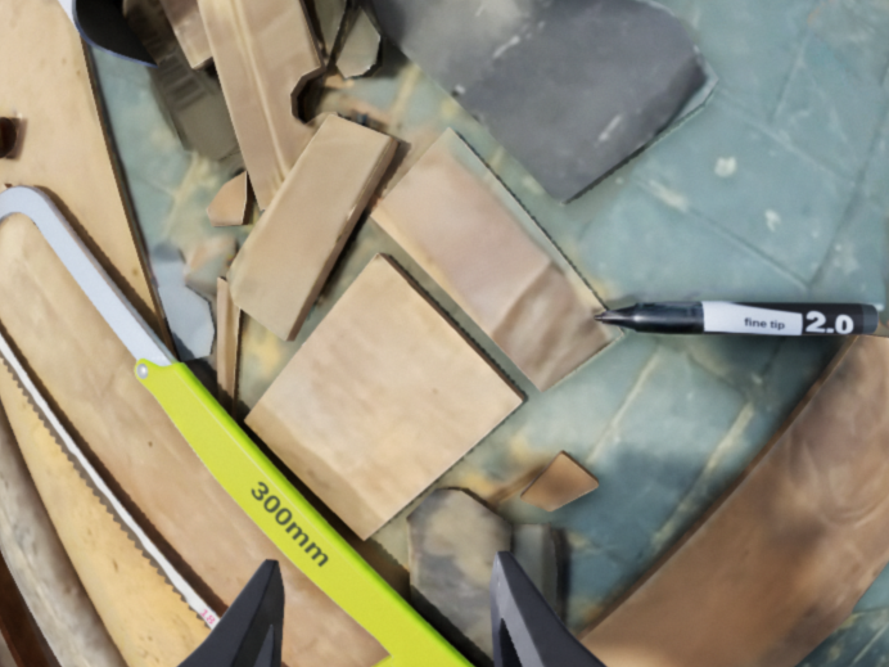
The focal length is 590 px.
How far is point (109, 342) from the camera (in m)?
0.28
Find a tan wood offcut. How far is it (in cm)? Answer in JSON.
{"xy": [370, 357], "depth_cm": 23.6}
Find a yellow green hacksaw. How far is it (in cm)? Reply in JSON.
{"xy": [193, 404], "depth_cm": 25.3}
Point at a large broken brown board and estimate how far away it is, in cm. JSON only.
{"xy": [770, 590], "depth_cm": 20.1}
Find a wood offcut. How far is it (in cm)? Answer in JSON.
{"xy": [303, 210], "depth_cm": 22.9}
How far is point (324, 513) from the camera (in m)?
0.27
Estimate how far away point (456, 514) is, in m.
0.24
